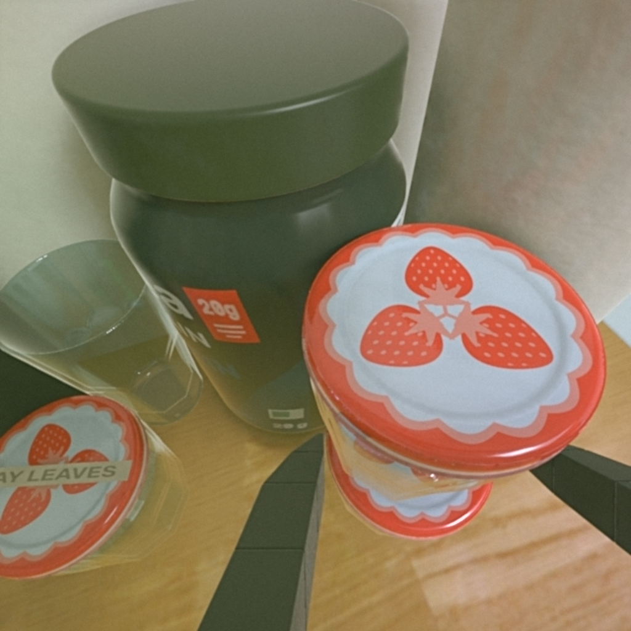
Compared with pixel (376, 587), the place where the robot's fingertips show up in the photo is higher.
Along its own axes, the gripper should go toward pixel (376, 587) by 0.8 cm left and 11.4 cm down.
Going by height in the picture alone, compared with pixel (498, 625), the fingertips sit higher.
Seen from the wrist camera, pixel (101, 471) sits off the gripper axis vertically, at 2.1 cm down.
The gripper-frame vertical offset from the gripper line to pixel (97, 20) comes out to 18.7 cm up.
